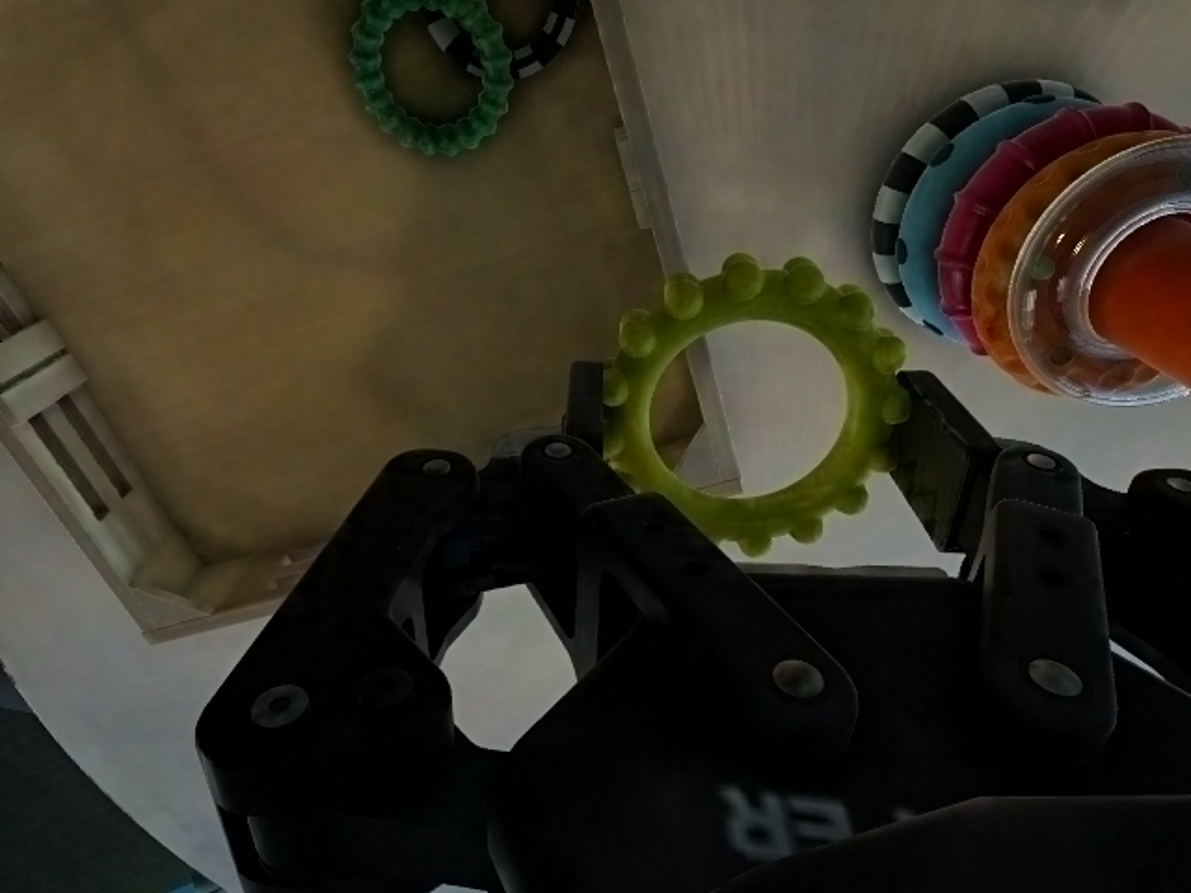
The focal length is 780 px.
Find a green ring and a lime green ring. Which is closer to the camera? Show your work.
Green ring: at (495, 101), depth ≈ 30.2 cm
Lime green ring: at (868, 371), depth ≈ 15.5 cm
Compare the depths: 15.5 < 30.2
Closer: lime green ring
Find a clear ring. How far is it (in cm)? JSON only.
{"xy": [1069, 220], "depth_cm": 22.4}
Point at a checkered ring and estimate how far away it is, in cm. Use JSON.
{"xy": [564, 17], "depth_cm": 29.5}
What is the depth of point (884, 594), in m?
0.10
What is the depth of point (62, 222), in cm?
34.0
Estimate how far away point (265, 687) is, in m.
0.08
